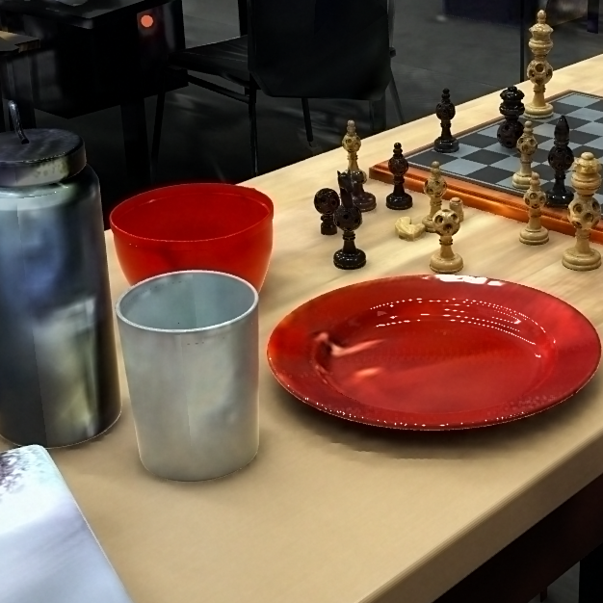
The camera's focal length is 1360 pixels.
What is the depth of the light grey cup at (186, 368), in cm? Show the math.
Physical size ~ 14.6 cm
Edge pixels: (186, 270), (186, 481)
Apparent size = 481 - 270 = 211 px
Distance from the camera = focal length * physical size / apparent size = 1360 * 14.6 / 211 = 94.1 cm
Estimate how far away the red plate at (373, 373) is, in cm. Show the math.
Physical size ~ 25.6 cm
Edge pixels: (267, 352), (602, 352)
Apparent size = 602 - 267 = 335 px
Distance from the camera = focal length * physical size / apparent size = 1360 * 25.6 / 335 = 103.9 cm
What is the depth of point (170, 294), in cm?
94.9
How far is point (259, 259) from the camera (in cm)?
114.3
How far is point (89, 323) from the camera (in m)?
0.933
